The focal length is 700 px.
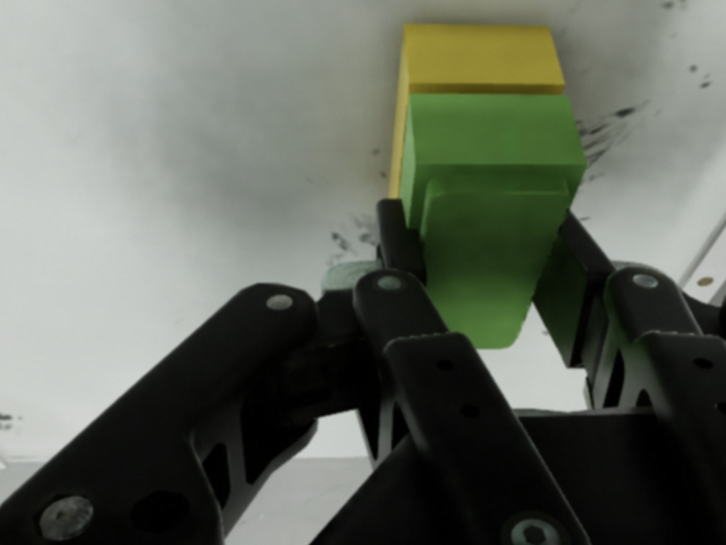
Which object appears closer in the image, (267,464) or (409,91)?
(267,464)

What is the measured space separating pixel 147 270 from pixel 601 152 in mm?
141

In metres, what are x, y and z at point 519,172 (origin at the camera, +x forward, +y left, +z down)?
(0.130, -0.029, -0.019)

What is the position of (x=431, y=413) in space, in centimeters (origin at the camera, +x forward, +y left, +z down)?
(8.3, -0.8, 1.7)

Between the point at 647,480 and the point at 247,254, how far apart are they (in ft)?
0.513

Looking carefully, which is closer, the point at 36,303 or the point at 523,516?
the point at 523,516

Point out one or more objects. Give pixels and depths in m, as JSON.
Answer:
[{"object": "green block", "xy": [468, 200], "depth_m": 0.129}]

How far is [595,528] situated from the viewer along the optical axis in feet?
0.253

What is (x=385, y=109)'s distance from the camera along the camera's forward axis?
0.172 metres

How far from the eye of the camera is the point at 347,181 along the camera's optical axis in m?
0.193

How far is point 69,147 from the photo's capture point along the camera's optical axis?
18.1 cm

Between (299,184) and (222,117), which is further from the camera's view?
(299,184)

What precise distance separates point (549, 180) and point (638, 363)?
0.138 feet

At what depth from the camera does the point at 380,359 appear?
0.334ft

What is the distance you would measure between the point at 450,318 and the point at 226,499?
77 mm

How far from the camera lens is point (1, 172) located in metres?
0.188

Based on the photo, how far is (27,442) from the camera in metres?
0.342

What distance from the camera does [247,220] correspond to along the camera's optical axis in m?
0.206
